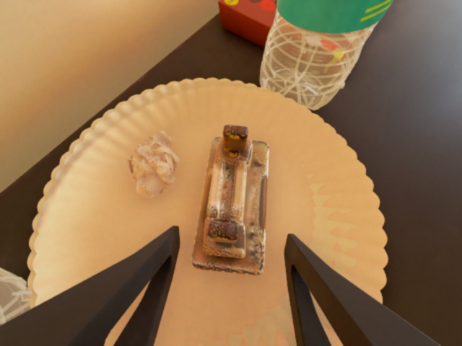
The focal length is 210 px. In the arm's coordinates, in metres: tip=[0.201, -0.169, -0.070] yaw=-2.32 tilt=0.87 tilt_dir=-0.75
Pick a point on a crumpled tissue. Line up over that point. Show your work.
Crumpled tissue: pixel (149, 175)
Going straight down, the gripper lands at: (232, 239)
Gap right in the image ≈ -0.048 m
Gap up in the image ≈ 0.030 m
Image right, in the arm's axes = (cos(yaw), sin(yaw)) = (cos(-2.32), sin(-2.32)) = (-0.681, -0.732)
Image up, in the arm's axes = (-sin(yaw), cos(yaw)) = (0.732, -0.681)
Move = gap right × image right + gap up × image up = -0.048 × (-0.681, -0.732) + 0.030 × (0.732, -0.681) = (0.055, 0.015) m
Goal = tip + move = (0.201, -0.169) + (0.055, 0.015) = (0.256, -0.154) m
Length of the move = √(0.055² + 0.015²) = 0.057 m
Lined up to begin with (within 0.02 m)? 0.057 ≥ 0.02, so no
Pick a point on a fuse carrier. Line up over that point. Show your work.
Fuse carrier: pixel (229, 165)
Going straight down, the gripper lands at: (232, 239)
Gap right in the image ≈ -0.004 m
Gap up in the image ≈ 0.038 m
Image right, in the arm's axes = (cos(yaw), sin(yaw)) = (cos(-2.32), sin(-2.32)) = (-0.681, -0.732)
Image up, in the arm's axes = (-sin(yaw), cos(yaw)) = (0.732, -0.681)
Move = gap right × image right + gap up × image up = -0.004 × (-0.681, -0.732) + 0.038 × (0.732, -0.681) = (0.031, -0.023) m
Goal = tip + move = (0.201, -0.169) + (0.031, -0.023) = (0.232, -0.192) m
Length of the move = √(0.031² + (-0.023)²) = 0.039 m
Lined up to begin with (within 0.02 m)? 0.039 ≥ 0.02, so no
